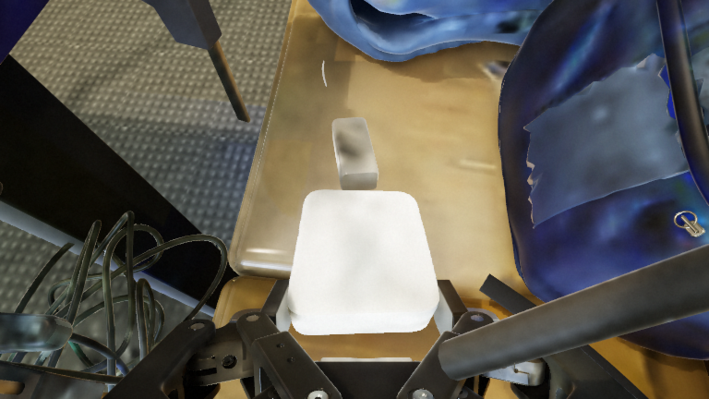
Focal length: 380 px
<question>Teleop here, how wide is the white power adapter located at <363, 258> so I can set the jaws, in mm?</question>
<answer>66 mm</answer>
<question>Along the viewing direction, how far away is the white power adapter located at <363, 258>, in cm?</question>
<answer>18.9 cm</answer>
